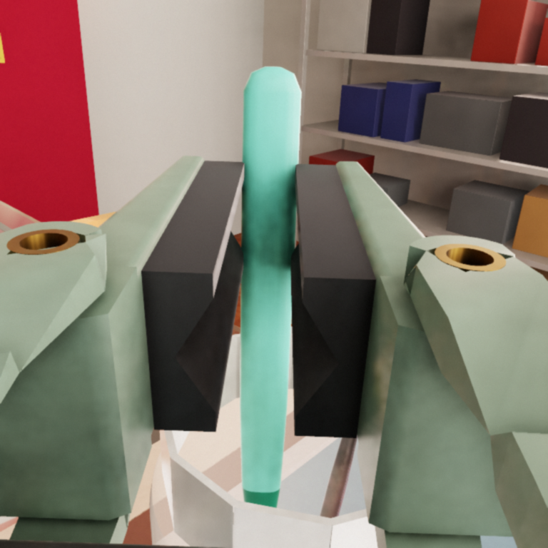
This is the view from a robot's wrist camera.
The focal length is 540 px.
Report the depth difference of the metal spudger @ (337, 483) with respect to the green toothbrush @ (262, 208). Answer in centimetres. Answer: Around 3.8 cm
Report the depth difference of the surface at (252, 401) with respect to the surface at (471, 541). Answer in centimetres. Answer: Around 6.7 cm
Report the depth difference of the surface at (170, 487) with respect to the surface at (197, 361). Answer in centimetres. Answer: Around 3.4 cm
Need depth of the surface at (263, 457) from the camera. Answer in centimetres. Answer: Around 12.9 cm
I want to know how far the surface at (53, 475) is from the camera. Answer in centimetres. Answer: Around 5.2 cm
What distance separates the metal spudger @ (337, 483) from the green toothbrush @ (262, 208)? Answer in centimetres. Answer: Around 7.9 cm
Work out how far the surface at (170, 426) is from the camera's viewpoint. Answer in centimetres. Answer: Around 6.5 cm
